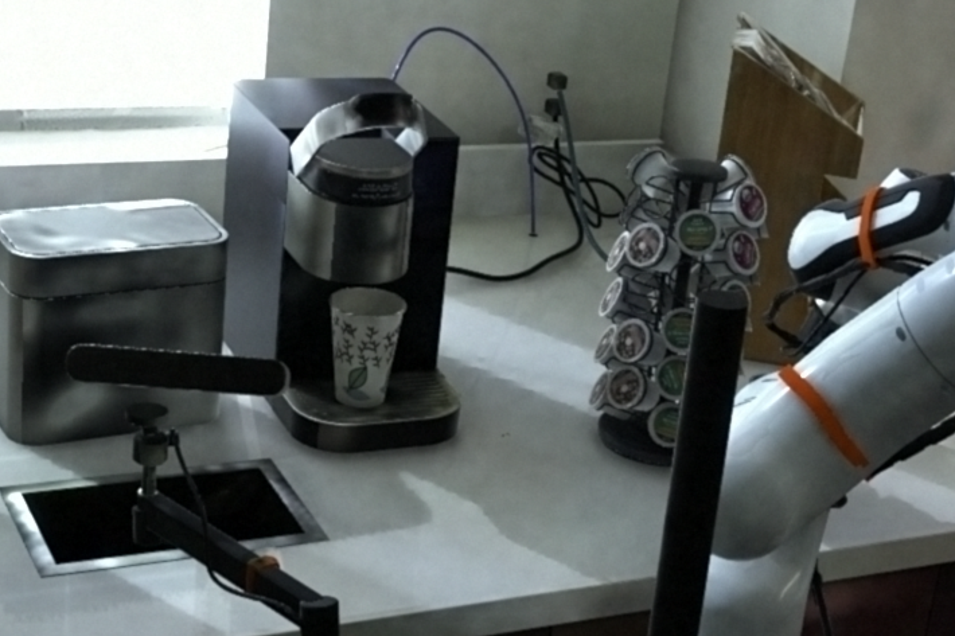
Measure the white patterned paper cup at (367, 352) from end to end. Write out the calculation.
Real size ~ 13.5 cm
Opposite edges: (367, 288), (367, 407)
Size in the image = 407 - 288 = 119 px
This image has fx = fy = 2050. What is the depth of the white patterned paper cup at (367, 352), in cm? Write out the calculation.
Depth = focal length * real size / size in the image = 2050 * 13.5 / 119 = 232.6 cm
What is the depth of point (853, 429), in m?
1.66
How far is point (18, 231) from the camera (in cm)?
216.1
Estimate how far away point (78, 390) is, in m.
2.19
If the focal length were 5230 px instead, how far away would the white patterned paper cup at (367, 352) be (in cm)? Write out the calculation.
Depth = focal length * real size / size in the image = 5230 * 13.5 / 119 = 593.3 cm
